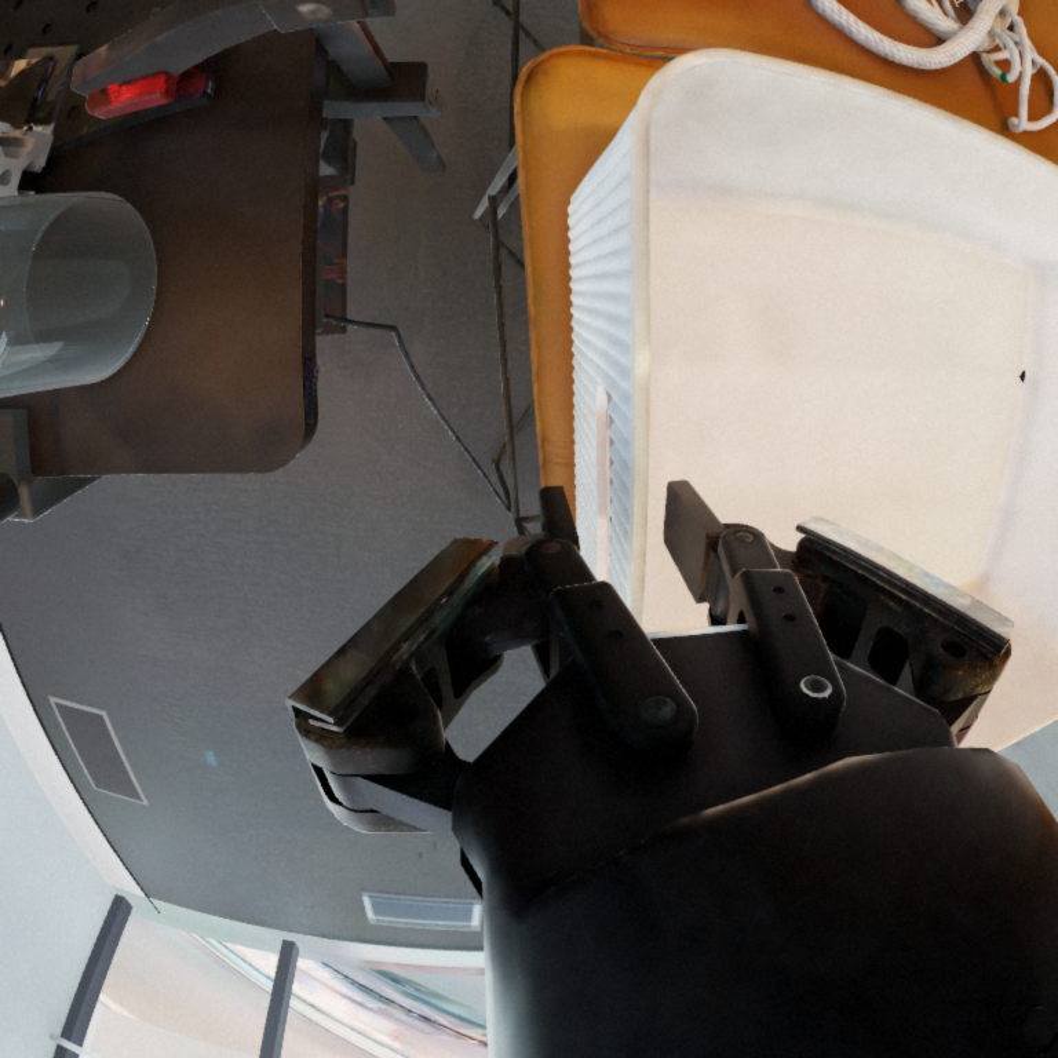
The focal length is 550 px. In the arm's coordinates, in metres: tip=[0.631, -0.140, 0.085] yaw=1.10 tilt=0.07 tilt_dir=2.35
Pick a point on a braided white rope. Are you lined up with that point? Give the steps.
Braided white rope: at (922, 58)
Spot straight below the gripper: (612, 504)
Offset right in the picture ~ 0.221 m
Offset up in the picture ~ 0.238 m
Picture right, in the arm's axes = (cos(yaw), sin(yaw)) = (cos(1.10), sin(1.10)) = (0.454, 0.891)
Picture up, in the arm's axes = (-sin(yaw), cos(yaw)) = (-0.891, 0.454)
Move = offset right * picture right + offset up * picture up = 0.221 * (0.454, 0.891) + 0.238 * (-0.891, 0.454) = (-0.112, 0.305) m
New position = tip + move = (0.631, -0.140) + (-0.112, 0.305) = (0.519, 0.165) m
Length of the move = sqrt((-0.112)**2 + 0.305**2) = 0.325 m
Lined up (within 0.02 m)? 0.325 >= 0.02, so no
